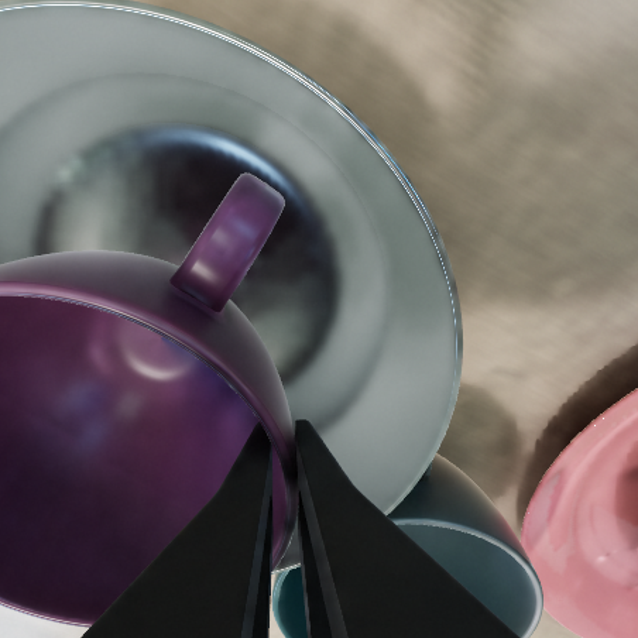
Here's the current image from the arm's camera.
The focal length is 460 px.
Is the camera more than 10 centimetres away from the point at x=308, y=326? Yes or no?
Yes.
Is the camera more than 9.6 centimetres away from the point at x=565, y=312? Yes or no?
Yes.
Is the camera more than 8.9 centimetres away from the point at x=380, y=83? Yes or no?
Yes.
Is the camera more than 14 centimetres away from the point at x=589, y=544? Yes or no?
Yes.
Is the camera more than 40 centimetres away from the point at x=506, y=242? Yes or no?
No.
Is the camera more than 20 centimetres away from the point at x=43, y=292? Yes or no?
No.
